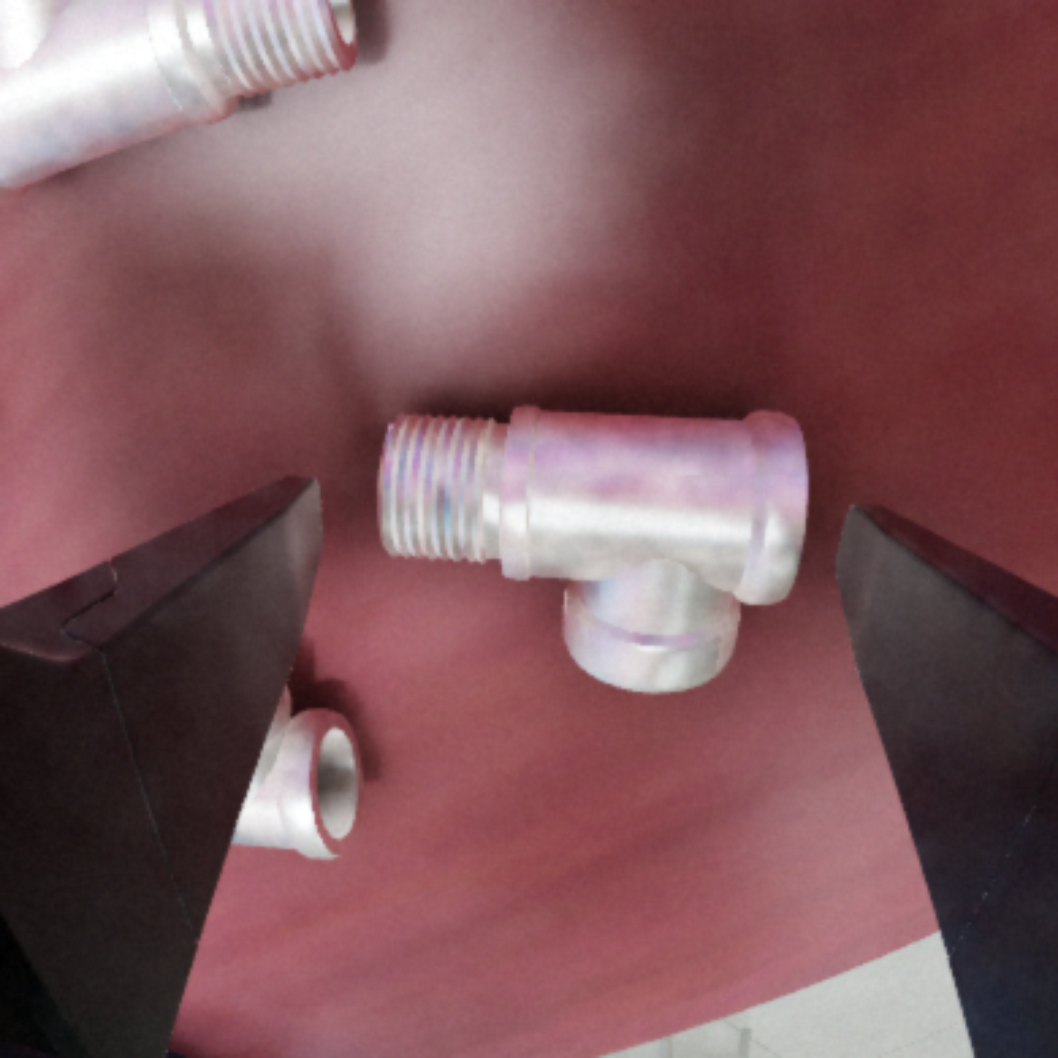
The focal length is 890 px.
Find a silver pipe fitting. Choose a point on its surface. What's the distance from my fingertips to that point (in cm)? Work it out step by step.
Where the fingertips would meet: at (585, 530), depth ≈ 11.3 cm
Silver pipe fitting: at (647, 527), depth ≈ 10.8 cm
Forward = object depth - fingertip depth = 10.8 - 11.3 = -0.5 cm
Right of the fingertips ≈ 0.7 cm
Down from the fingertips ≈ 0.0 cm
Straight-line distance = √(forward² + right² + down²) = √((-0.5)² + 0.7² + 0.0²) = 0.9 cm
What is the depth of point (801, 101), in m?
0.105
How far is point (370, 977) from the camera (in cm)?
19.8
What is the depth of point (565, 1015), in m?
0.206
